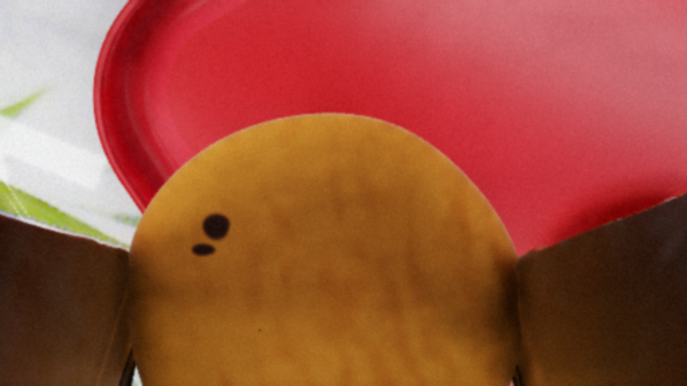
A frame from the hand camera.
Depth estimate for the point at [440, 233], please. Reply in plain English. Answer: From where the picture was taken, the point at [440, 233] is about 7.8 centimeters away.
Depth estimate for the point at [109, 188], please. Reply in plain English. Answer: From where the picture was taken, the point at [109, 188] is about 14.4 centimeters away.
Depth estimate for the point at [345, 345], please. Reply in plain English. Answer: From where the picture was taken, the point at [345, 345] is about 7.9 centimeters away.
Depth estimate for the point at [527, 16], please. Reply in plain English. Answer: From where the picture was taken, the point at [527, 16] is about 13.6 centimeters away.
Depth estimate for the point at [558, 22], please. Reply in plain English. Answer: From where the picture was taken, the point at [558, 22] is about 13.6 centimeters away.
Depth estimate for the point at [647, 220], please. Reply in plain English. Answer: From where the picture was taken, the point at [647, 220] is about 5.0 centimeters away.
